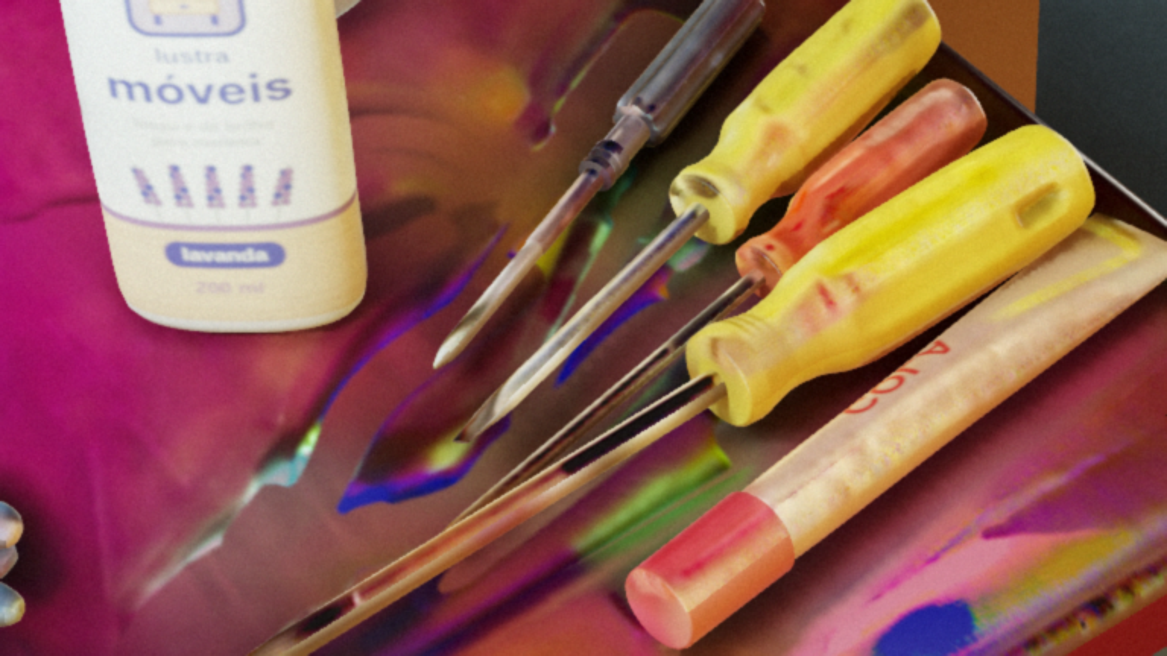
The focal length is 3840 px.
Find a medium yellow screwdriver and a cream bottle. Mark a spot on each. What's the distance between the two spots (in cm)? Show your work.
Medium yellow screwdriver: at (803, 100), depth ≈ 96.9 cm
Cream bottle: at (173, 85), depth ≈ 89.5 cm
Difference across the image ≈ 15.1 cm
Depth difference = 96.9 - 89.5 = 7.4 cm
Total distance = √(difference across the image² + depth difference²) = √(15.1² + 7.4²) = 16.8 cm
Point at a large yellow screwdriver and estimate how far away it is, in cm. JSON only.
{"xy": [918, 268], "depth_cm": 92.4}
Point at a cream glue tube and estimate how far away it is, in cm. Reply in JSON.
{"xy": [1046, 302], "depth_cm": 93.1}
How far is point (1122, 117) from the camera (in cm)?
118.1
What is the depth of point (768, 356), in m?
0.907
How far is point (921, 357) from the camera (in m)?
0.917
